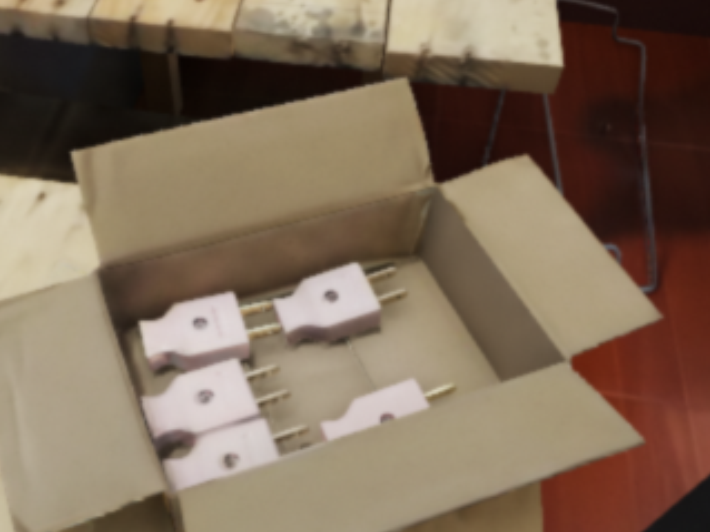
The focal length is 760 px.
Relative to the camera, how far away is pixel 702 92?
1.42 meters

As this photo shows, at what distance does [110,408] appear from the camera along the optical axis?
251 millimetres

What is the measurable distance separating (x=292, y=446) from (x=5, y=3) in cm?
35.8

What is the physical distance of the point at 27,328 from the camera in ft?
0.87

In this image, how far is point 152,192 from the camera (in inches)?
11.65

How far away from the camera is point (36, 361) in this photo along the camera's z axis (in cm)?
25.8

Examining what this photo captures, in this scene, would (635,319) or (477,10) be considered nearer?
(635,319)

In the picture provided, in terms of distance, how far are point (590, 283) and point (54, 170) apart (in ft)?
1.60

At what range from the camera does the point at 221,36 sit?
18.65 inches

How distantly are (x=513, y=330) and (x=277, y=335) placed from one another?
100 mm

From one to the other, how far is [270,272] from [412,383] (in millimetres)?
79

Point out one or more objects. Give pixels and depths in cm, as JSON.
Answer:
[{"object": "pink plug", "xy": [170, 412], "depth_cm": 28.6}]

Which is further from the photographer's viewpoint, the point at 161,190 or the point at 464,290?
the point at 464,290

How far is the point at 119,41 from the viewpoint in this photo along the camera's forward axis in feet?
1.58

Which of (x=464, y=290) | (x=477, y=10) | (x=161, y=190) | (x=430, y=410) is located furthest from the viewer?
(x=477, y=10)

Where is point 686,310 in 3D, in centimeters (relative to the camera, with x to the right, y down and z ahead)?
(44.9, 6.3, 110.1)

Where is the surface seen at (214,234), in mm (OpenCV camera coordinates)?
(-57, -12, 301)

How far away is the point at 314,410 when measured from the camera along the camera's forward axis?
0.31 metres
